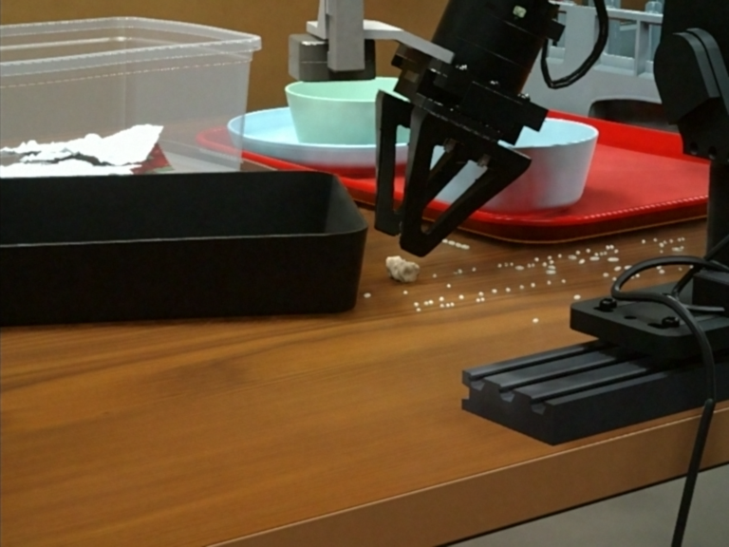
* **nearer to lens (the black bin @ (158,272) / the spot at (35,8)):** The black bin @ (158,272)
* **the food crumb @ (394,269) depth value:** 101.4 centimetres
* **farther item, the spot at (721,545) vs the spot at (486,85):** The spot at (721,545)
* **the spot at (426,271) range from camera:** 103.9 centimetres
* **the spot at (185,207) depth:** 109.6 centimetres
